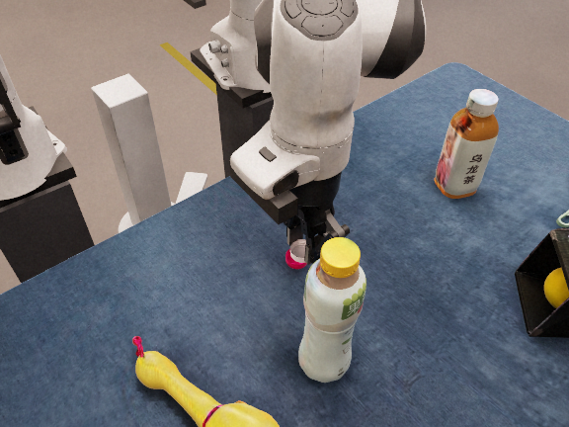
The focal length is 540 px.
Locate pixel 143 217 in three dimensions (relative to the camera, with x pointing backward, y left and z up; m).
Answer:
(-1.216, 0.316, -0.010)

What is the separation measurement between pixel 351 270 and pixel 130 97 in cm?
65.6

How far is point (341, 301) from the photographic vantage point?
54.0 centimetres

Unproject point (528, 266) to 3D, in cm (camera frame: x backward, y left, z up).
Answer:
(-76.5, -34.6, -7.5)

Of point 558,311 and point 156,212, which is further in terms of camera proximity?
point 156,212

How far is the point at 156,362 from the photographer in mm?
636

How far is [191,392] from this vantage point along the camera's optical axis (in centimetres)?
61.7

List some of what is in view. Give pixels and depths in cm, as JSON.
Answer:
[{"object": "white bottle", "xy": [334, 330], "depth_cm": 57.8}, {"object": "yellow rubber chicken", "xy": [198, 406], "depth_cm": 60.4}]

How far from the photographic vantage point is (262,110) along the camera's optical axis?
1061 millimetres

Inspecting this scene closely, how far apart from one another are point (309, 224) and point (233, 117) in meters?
0.543

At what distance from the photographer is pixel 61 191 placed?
0.897 m

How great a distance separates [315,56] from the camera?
1.531ft

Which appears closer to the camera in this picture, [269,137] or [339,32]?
[339,32]

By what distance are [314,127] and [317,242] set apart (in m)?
0.193

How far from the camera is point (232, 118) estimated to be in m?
1.139

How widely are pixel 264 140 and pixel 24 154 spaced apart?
22.8 centimetres

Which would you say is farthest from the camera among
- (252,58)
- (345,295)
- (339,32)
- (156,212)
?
(156,212)

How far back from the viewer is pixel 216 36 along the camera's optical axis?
1.065 metres
